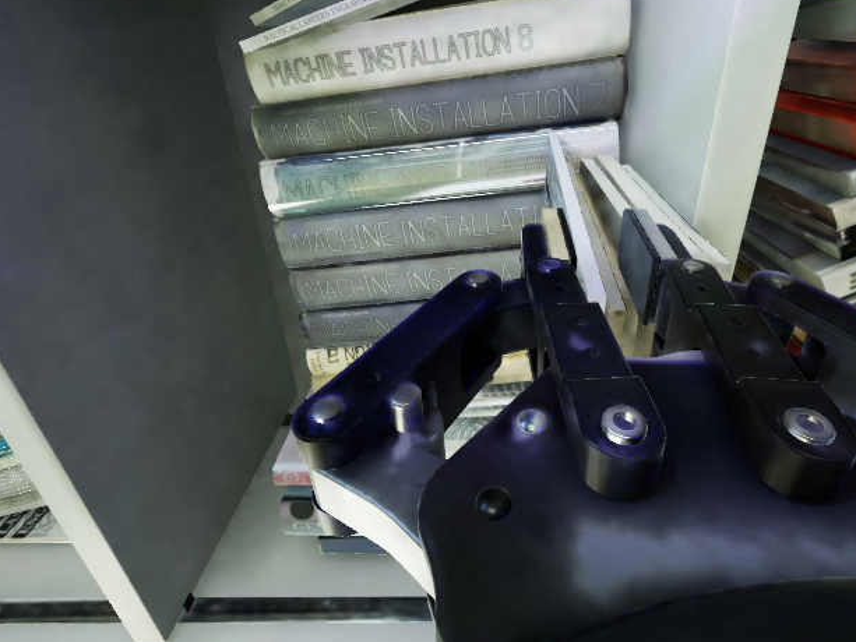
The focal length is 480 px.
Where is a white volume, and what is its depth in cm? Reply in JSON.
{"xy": [532, 31], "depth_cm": 30.5}
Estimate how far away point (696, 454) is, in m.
0.074
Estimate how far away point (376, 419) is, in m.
0.083
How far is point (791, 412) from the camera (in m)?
0.069
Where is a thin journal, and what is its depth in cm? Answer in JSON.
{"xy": [331, 16], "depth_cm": 26.8}
